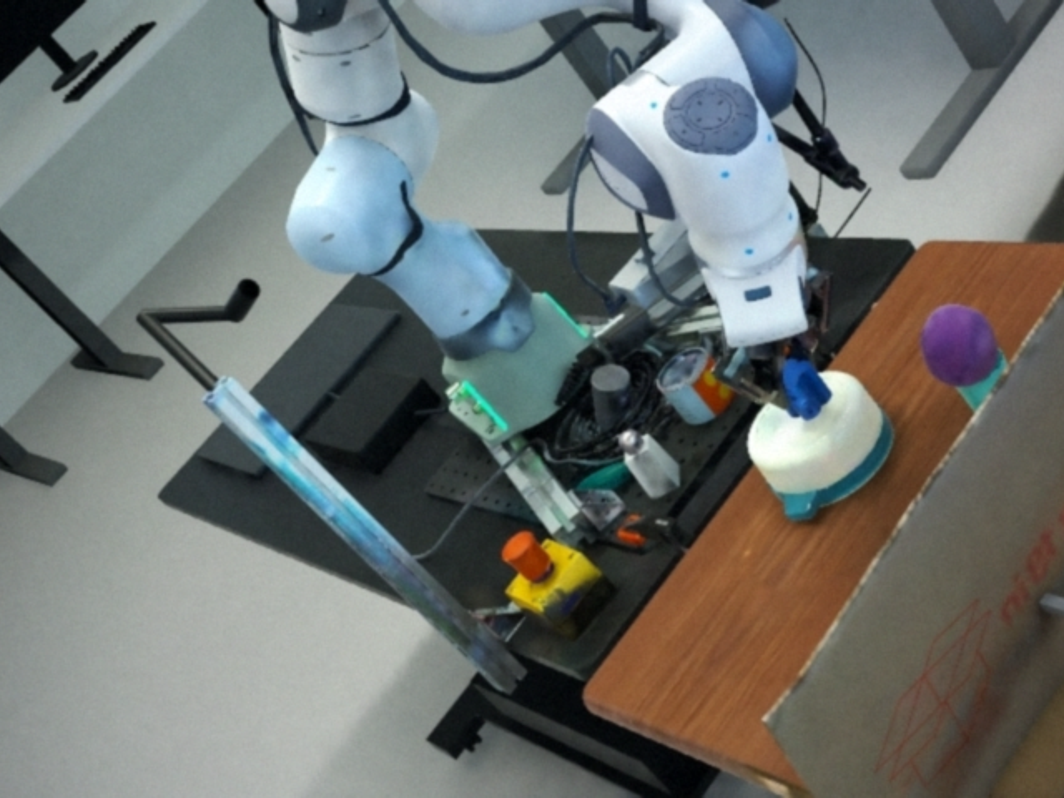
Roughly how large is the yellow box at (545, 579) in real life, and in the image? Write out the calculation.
True size ≈ 11.5 cm
Endpoints: (503, 548), (595, 616)
Size in pixels = √((595 - 503)² + (616 - 548)²) = 114 px
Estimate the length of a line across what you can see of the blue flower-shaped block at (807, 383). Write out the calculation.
True size ≈ 5.3 cm
Endpoints: (807, 361), (807, 420)
Size in pixels = 420 - 361 = 59 px
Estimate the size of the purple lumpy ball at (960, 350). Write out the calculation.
True size ≈ 6.9 cm
Endpoints: (945, 306), (972, 385)
Size in pixels = √((972 - 945)² + (385 - 306)²) = 83 px
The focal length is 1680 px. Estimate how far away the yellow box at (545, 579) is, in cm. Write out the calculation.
Distance from the camera = focal length · true size / size in pixels = 1680 · 11.5 / 114 = 169.5 cm
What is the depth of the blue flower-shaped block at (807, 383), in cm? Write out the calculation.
Distance from the camera = focal length · true size / size in pixels = 1680 · 5.3 / 59 = 150.9 cm
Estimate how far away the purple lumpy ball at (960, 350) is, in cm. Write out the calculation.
Distance from the camera = focal length · true size / size in pixels = 1680 · 6.9 / 83 = 139.7 cm
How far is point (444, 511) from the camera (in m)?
2.04
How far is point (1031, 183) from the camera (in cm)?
310.6
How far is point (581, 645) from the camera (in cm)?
167.5
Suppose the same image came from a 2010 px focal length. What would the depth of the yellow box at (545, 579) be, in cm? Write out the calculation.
Distance from the camera = focal length · true size / size in pixels = 2010 · 11.5 / 114 = 202.8 cm
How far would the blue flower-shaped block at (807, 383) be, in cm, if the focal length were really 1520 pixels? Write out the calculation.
Distance from the camera = focal length · true size / size in pixels = 1520 · 5.3 / 59 = 136.5 cm
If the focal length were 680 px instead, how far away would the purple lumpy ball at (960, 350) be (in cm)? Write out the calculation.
Distance from the camera = focal length · true size / size in pixels = 680 · 6.9 / 83 = 56.5 cm
